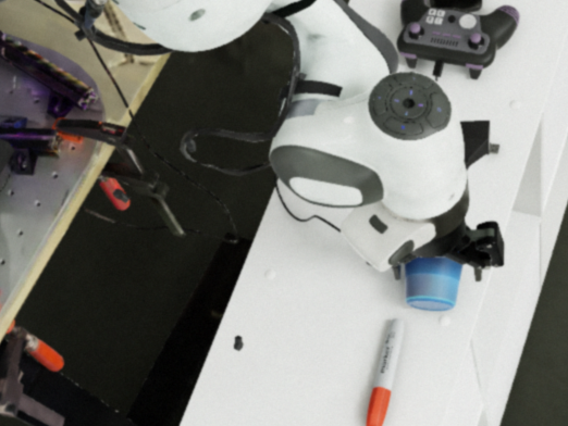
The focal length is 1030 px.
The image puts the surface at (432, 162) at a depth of 0.9 metres.
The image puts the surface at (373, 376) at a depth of 1.2 metres.
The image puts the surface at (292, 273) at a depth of 1.3 metres.
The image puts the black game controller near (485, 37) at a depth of 1.3 metres.
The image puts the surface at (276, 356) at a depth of 1.2 metres.
